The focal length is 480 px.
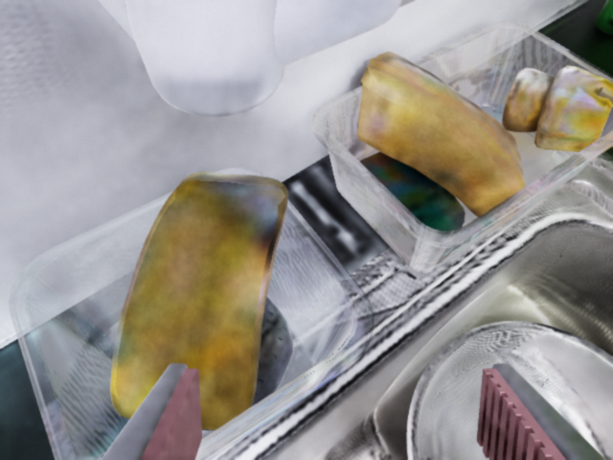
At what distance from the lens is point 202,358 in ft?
0.62

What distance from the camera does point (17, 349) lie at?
0.824 ft

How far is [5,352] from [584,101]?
0.33 meters

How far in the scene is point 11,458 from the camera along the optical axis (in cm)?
22.4

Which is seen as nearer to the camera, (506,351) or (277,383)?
(277,383)

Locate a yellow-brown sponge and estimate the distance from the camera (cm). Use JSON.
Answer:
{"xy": [407, 134], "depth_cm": 25.9}

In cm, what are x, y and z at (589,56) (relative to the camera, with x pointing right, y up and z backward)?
(22.8, 14.0, -38.8)

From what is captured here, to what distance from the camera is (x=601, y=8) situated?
42.2 cm

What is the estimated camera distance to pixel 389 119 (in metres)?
0.26

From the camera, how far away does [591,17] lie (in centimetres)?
41.4

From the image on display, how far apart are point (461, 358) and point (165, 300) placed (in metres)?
0.28

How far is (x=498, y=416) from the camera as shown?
10.5 centimetres

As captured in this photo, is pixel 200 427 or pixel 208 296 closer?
pixel 200 427

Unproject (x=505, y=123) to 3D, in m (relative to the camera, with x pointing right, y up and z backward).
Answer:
(0.118, 0.063, -0.285)

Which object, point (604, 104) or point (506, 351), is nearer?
point (604, 104)

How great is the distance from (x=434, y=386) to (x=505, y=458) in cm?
29.5

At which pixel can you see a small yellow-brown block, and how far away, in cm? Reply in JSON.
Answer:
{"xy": [582, 101], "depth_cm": 25.4}

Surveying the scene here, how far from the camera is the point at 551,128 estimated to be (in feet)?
0.87

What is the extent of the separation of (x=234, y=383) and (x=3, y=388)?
0.13m
